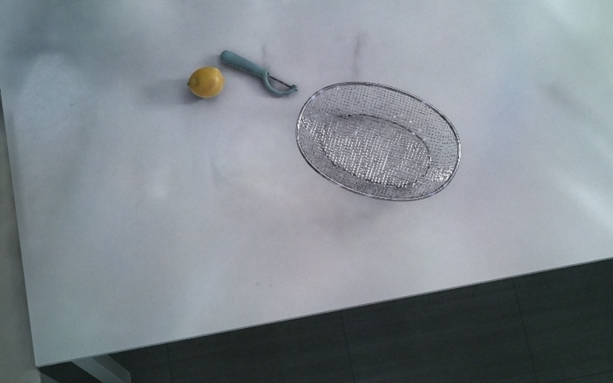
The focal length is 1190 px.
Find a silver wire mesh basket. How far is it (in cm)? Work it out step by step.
Position in the image: (439, 112)
Edges: (362, 196), (393, 87)
Span in the image = √((393 − 362)² + (196 − 87)²) = 113 px
Real span ≈ 22.0 cm
Distance from the camera = focal length × real span / span in the image = 1190 × 22.0 / 113 = 231.7 cm
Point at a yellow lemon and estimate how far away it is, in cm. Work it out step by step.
Position in the image: (203, 84)
Edges: (195, 94), (219, 70)
Span in the image = √((219 − 195)² + (94 − 70)²) = 34 px
Real span ≈ 6.4 cm
Distance from the camera = focal length × real span / span in the image = 1190 × 6.4 / 34 = 224.0 cm
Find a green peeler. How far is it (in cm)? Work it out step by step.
Position in the image: (262, 72)
Edges: (220, 55), (292, 93)
Span in the image = √((292 − 220)² + (93 − 55)²) = 81 px
Real span ≈ 15.8 cm
Distance from the camera = focal length × real span / span in the image = 1190 × 15.8 / 81 = 232.1 cm
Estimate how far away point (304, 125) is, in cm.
227.4
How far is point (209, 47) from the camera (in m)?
2.319
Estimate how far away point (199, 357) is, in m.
2.906
